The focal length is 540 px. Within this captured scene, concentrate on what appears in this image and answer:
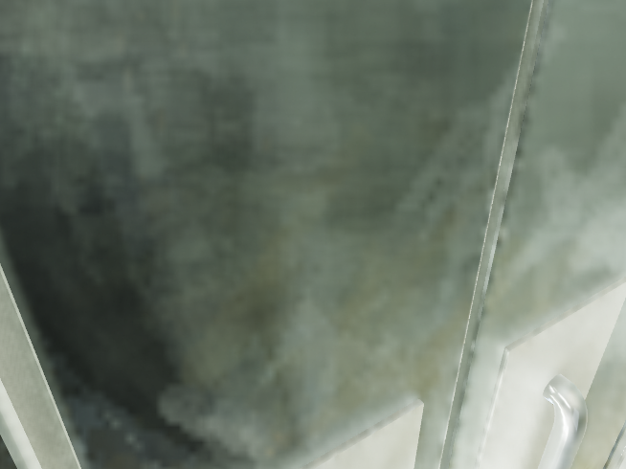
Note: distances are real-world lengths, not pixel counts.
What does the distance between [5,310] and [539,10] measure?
0.090 meters

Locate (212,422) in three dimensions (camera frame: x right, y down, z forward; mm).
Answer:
(-16, 30, 87)

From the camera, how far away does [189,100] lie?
0.199 feet

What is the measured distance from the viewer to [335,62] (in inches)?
2.71

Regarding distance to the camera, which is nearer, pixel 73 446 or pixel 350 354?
pixel 73 446

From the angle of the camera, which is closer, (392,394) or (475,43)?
(475,43)

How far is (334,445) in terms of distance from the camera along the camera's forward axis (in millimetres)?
112

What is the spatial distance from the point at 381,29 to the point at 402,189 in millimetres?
26

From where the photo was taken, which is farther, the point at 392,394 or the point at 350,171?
the point at 392,394

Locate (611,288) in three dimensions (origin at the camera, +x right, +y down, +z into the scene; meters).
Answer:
(0.087, 0.016, 0.156)

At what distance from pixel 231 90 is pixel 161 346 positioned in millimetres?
36

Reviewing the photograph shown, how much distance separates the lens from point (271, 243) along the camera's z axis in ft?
0.252

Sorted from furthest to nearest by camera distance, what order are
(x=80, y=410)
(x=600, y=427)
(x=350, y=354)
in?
1. (x=600, y=427)
2. (x=350, y=354)
3. (x=80, y=410)

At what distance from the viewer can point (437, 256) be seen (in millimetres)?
101

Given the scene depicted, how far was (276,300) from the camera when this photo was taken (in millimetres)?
83

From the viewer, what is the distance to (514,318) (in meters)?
0.132

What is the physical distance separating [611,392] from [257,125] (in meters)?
0.205

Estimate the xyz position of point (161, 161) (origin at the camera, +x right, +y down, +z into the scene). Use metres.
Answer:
(-0.017, -0.008, 0.062)

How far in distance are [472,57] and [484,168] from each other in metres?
0.022

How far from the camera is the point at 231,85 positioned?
0.205 feet

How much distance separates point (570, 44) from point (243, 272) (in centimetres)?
7.0

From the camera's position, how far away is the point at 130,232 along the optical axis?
0.210ft

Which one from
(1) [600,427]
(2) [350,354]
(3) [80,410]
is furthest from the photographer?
(1) [600,427]
